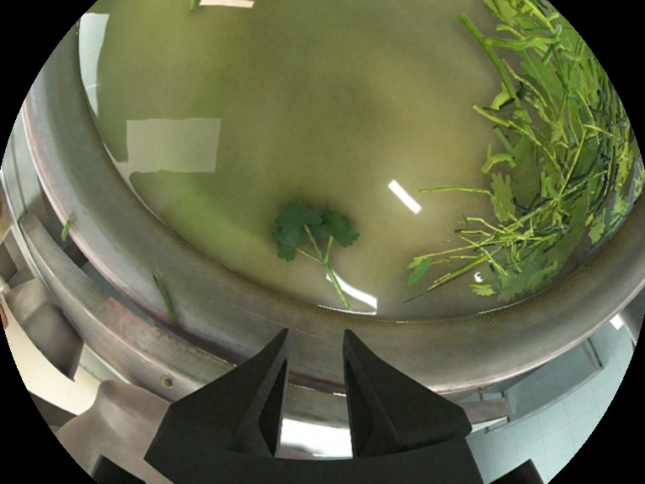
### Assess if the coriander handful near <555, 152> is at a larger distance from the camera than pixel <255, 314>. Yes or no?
No

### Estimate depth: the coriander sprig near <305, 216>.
About 11.9 centimeters

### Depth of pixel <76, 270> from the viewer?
About 11.0 centimeters

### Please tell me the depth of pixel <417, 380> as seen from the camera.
About 14.6 centimeters

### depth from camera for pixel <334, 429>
About 11.2 centimeters

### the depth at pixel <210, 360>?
About 12.0 centimeters

